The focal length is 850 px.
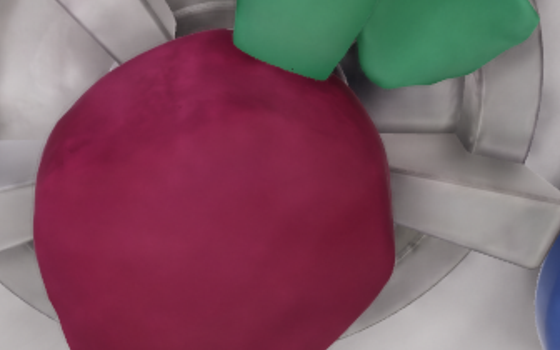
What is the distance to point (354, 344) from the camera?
222 mm

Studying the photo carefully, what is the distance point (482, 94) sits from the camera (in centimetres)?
17.6

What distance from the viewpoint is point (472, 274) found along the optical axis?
21.4 cm

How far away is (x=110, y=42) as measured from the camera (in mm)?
149

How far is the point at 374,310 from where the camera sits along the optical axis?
7.98 inches

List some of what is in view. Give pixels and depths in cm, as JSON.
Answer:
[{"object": "pink plush radish", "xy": [240, 265], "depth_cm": 13.2}]

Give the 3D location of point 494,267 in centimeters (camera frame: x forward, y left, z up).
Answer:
(21.4, -5.2, -2.2)

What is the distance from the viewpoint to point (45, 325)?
0.211 m

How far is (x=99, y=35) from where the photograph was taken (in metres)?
0.148

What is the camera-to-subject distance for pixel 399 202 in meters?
0.171

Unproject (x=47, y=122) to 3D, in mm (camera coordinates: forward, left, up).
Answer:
(173, 48, 11)

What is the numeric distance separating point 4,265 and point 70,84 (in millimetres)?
47
